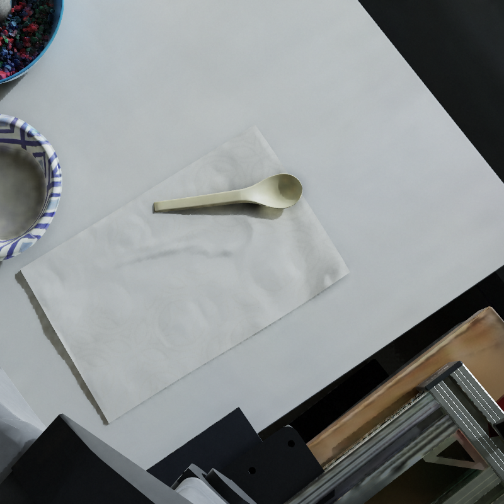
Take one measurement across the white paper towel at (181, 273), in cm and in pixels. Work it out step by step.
Actual size: about 28.2 cm
Opposite edges: (64, 346), (304, 198)
Apparent size = sqrt((304 - 64)^2 + (346 - 198)^2) = 282 px
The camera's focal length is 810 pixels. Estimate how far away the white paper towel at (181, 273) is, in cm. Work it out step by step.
Distance from the camera = focal length * actual size / apparent size = 810 * 28.2 / 282 = 81.0 cm
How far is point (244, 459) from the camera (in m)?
0.687
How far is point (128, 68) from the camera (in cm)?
85.9
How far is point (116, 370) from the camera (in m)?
0.803
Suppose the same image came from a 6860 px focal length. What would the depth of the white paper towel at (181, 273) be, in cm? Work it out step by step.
Distance from the camera = focal length * actual size / apparent size = 6860 * 28.2 / 282 = 686.0 cm
